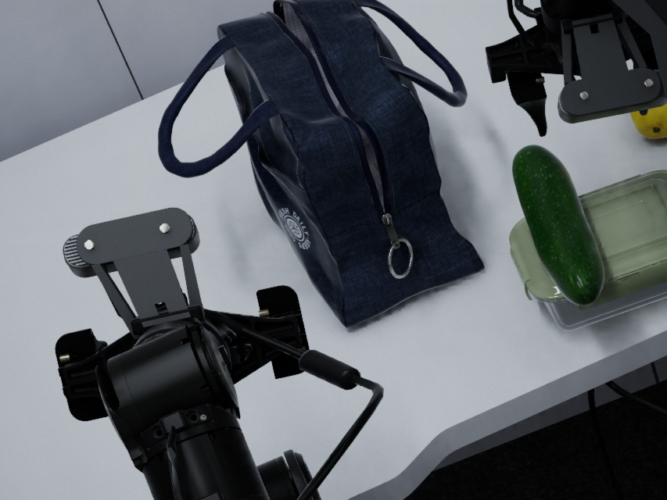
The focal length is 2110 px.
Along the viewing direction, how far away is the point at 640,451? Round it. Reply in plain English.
The point at 640,451 sits about 2.4 m away.
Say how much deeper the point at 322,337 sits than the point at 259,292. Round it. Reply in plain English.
The point at 322,337 is 0.4 m farther back.
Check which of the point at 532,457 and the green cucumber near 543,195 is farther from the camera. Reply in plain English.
The point at 532,457, I'd say.
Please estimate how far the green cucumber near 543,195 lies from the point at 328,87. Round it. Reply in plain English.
About 0.3 m apart.
